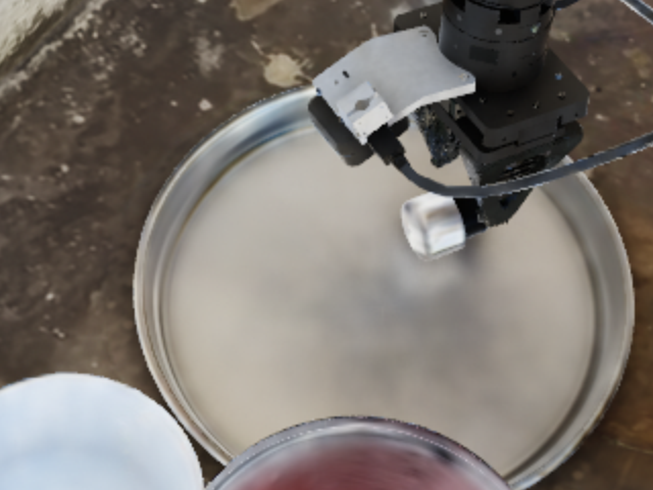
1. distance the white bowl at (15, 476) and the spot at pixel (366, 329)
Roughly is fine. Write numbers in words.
twenty-one centimetres
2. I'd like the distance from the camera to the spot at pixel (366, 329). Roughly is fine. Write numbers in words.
one hundred twenty-five centimetres
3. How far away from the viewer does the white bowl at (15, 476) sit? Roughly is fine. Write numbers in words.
one hundred nineteen centimetres
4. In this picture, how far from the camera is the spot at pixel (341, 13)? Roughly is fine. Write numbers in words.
one hundred thirty-five centimetres
